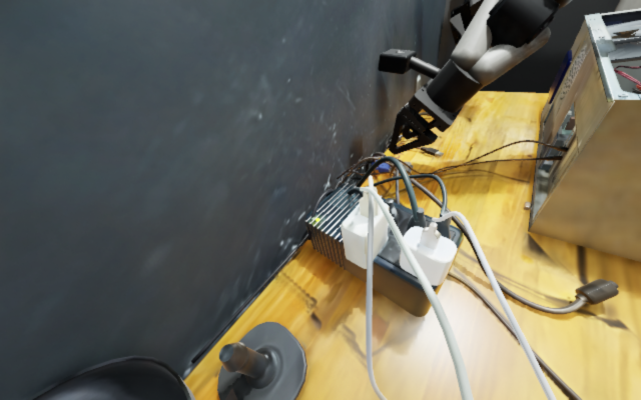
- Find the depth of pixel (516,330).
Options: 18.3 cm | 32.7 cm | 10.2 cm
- 10.2 cm
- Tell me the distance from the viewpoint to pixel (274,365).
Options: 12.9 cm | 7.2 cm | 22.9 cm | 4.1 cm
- 22.9 cm
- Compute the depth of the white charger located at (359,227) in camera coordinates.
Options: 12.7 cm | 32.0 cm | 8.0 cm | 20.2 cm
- 20.2 cm
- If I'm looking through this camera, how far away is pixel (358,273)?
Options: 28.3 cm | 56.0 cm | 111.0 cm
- 28.3 cm
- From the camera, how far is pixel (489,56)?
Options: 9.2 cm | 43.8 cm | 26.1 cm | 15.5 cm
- 26.1 cm
